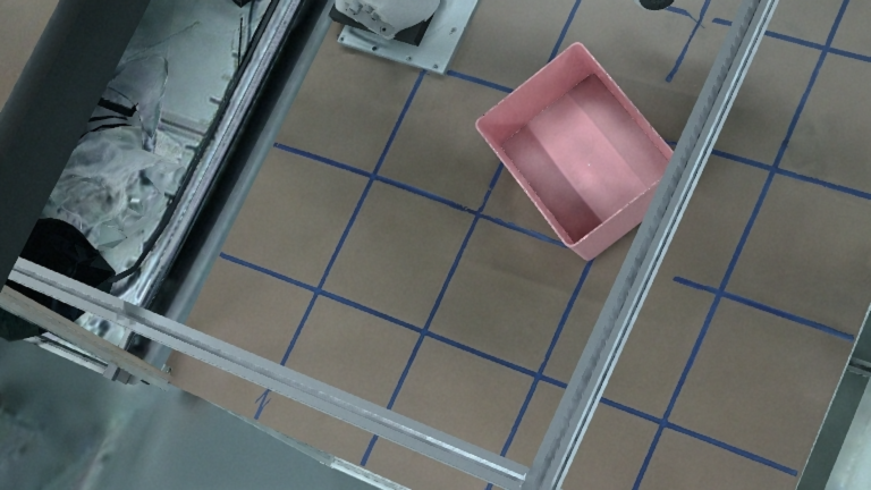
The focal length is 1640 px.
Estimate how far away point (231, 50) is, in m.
4.247
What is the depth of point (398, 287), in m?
2.992
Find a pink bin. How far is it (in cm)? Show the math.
Location: (588, 201)
Edges: (526, 81), (639, 223)
Apparent span = √((639 - 526)² + (223 - 81)²) = 181 px
Actual span ≈ 33.4 cm
Distance = focal length × actual span / apparent span = 1640 × 33.4 / 181 = 302.6 cm
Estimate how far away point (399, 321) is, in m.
2.966
